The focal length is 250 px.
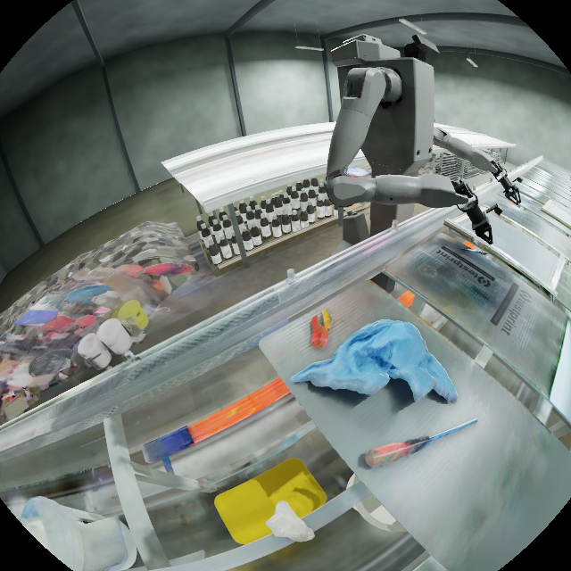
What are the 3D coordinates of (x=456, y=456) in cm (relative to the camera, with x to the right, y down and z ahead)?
(33.2, 33.2, 31.1)

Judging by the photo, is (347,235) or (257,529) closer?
(257,529)

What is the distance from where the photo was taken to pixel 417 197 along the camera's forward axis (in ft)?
2.278

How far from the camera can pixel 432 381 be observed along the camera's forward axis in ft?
1.310

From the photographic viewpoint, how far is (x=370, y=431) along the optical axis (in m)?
0.398

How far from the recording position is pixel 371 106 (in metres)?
0.629

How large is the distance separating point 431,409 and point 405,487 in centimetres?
17.3

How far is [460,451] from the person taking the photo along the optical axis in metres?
0.316

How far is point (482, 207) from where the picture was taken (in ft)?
3.294

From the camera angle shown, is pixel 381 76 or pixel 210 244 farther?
pixel 210 244

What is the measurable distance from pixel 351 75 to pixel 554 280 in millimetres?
1078

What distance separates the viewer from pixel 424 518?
0.239m

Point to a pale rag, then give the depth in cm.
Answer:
(292, 529), 27.2 cm

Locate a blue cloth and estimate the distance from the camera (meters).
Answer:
(348,367), 0.480 meters

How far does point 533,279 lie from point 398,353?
0.693 meters

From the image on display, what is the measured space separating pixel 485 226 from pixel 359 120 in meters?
0.561

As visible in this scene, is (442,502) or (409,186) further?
(409,186)

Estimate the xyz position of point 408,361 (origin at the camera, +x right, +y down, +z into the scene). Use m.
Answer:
(0.262, 0.163, 0.462)

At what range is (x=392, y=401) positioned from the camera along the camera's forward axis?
436 mm
